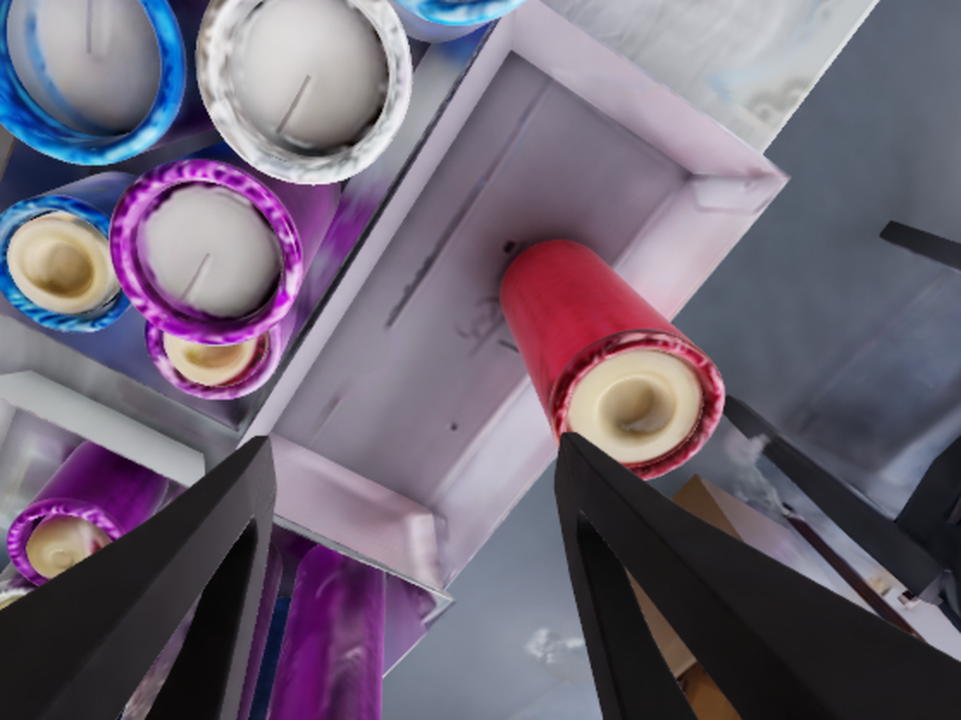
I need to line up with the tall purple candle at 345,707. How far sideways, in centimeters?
2.9cm left
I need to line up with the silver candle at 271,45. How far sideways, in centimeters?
3.5cm left
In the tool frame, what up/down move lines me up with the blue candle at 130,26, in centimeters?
7.4cm up
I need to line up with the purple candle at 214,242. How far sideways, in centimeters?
5.4cm left
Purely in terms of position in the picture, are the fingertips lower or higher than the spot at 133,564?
higher
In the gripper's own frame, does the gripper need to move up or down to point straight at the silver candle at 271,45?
up
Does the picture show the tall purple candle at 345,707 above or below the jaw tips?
below
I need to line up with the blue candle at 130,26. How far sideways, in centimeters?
6.9cm left
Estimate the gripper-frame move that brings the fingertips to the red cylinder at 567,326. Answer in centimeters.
5.1cm right, then 1.5cm down, then 7.7cm forward
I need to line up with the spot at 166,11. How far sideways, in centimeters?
5.6cm left
